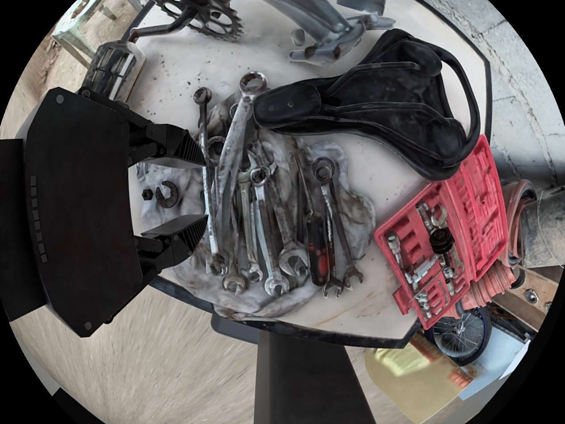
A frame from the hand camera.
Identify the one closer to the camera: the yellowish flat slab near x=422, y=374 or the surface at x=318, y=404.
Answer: The surface at x=318, y=404
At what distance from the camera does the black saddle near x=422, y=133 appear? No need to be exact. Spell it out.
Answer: Nineteen centimetres
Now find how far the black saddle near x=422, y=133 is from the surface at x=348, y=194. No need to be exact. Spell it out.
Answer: Twelve centimetres
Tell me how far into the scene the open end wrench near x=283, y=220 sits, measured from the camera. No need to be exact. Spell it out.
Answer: Twenty-two centimetres
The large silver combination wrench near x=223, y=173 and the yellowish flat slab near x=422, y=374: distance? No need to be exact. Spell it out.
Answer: One hundred twenty-nine centimetres
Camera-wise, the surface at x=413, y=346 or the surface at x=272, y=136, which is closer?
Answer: The surface at x=272, y=136
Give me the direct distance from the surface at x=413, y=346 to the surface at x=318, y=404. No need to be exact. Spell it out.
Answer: One hundred two centimetres
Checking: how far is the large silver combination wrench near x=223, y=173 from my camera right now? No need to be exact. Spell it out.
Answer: Twenty centimetres
